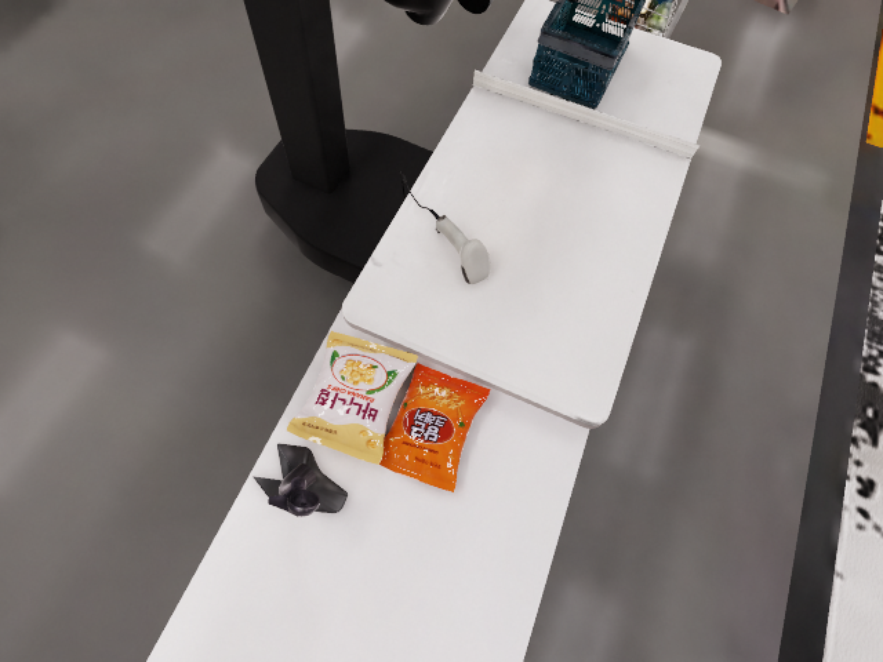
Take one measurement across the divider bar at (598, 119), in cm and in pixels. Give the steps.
Actual span: about 60.4 cm
Edge pixels: (473, 77), (695, 152)
Span in the image = sqrt((695 - 473)^2 + (152 - 77)^2) = 234 px
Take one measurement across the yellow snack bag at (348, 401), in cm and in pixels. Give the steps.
Actual span: about 22.7 cm
Edge pixels: (332, 448), (370, 342)
Span in the image = sqrt((370 - 332)^2 + (448 - 342)^2) = 113 px
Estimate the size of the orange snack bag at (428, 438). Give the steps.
Actual span: about 21.6 cm
Edge pixels: (414, 479), (451, 376)
Span in the image = sqrt((451 - 414)^2 + (479 - 376)^2) = 109 px
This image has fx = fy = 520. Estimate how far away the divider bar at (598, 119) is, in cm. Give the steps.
Distance from the camera = focal length * actual span / span in the image = 520 * 60.4 / 234 = 134.2 cm
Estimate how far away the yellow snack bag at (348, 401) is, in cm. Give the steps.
Distance from the camera = focal length * actual span / span in the image = 520 * 22.7 / 113 = 104.5 cm
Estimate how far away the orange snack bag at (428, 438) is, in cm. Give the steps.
Distance from the camera = focal length * actual span / span in the image = 520 * 21.6 / 109 = 103.0 cm
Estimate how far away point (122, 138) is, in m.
2.239
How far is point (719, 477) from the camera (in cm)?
175.8
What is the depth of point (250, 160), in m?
2.221
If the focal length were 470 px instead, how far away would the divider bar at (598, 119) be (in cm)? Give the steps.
Distance from the camera = focal length * actual span / span in the image = 470 * 60.4 / 234 = 121.3 cm
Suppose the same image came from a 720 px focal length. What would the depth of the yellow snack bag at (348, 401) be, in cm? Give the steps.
Distance from the camera = focal length * actual span / span in the image = 720 * 22.7 / 113 = 144.6 cm
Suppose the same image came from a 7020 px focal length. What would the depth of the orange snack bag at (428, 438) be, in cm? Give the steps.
Distance from the camera = focal length * actual span / span in the image = 7020 * 21.6 / 109 = 1391.1 cm
